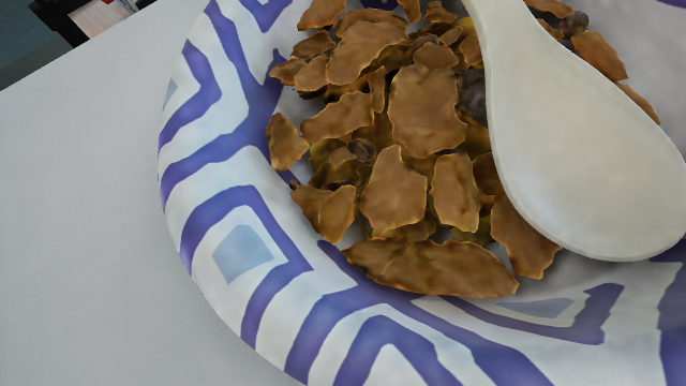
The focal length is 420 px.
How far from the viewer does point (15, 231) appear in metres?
0.149

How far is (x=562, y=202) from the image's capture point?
0.286 ft

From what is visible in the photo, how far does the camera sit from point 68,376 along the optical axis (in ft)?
0.376

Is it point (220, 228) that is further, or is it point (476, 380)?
point (220, 228)

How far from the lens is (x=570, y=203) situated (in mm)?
87

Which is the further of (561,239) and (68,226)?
(68,226)

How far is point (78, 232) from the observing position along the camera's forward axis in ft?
0.460

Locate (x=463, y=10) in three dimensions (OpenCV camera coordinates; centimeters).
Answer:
(3.9, -6.0, 13.7)

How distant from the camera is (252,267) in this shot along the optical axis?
7.2 cm

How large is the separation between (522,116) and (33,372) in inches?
5.74

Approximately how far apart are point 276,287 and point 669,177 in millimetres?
80

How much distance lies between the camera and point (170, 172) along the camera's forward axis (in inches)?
3.41

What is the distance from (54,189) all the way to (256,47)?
0.098 meters

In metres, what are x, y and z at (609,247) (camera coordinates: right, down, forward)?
(0.050, 0.010, 0.079)

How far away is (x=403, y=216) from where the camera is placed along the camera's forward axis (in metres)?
0.093

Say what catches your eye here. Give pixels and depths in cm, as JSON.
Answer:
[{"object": "bran flakes", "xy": [412, 113], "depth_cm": 10.3}, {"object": "cream utensil", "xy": [623, 181], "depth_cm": 8.8}]

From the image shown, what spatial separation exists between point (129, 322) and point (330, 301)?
0.078 metres

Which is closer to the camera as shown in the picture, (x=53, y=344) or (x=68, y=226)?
(x=53, y=344)
